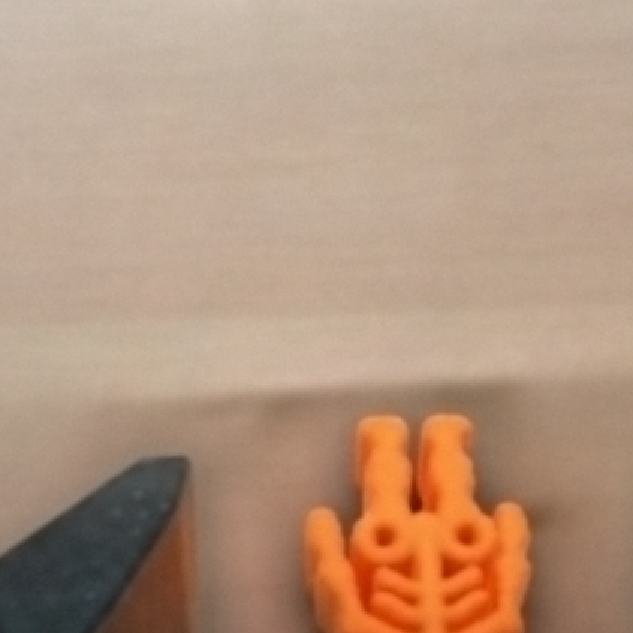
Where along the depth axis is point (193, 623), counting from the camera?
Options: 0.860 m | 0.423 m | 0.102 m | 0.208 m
0.102 m
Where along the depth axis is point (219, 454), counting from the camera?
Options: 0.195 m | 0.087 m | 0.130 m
0.130 m
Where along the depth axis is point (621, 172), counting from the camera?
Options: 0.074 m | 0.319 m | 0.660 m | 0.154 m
0.154 m
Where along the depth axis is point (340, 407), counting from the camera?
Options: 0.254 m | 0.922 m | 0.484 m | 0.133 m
0.133 m
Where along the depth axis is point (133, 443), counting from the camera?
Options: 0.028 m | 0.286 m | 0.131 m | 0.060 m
0.131 m
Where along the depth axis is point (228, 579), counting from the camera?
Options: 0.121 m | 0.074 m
0.121 m
